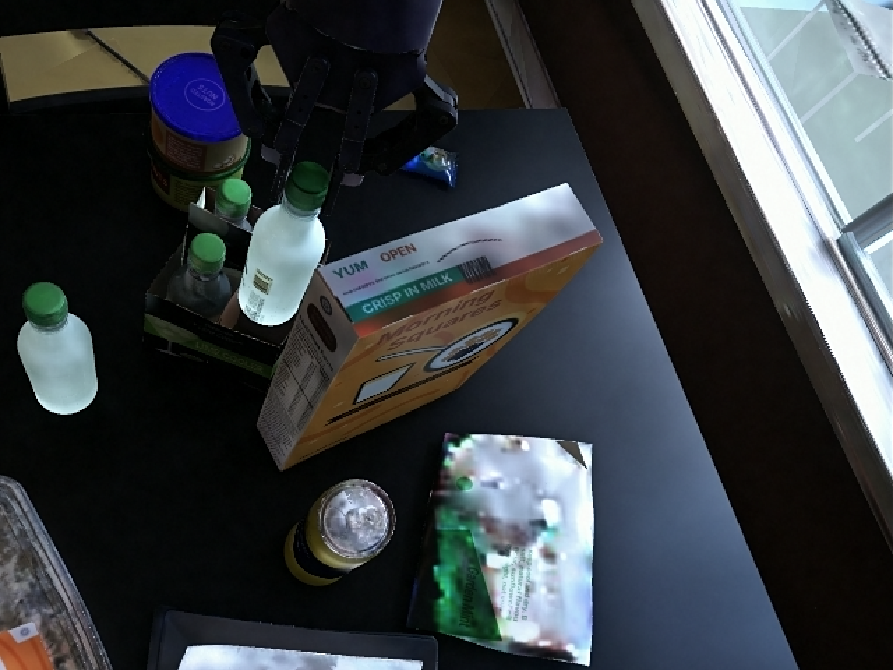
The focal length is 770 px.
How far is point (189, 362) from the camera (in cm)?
67.9
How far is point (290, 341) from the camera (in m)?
0.515
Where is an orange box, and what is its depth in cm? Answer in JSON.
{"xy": [512, 261], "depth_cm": 48.5}
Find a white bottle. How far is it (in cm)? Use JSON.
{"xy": [292, 263], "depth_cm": 50.7}
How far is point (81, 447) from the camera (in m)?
0.627
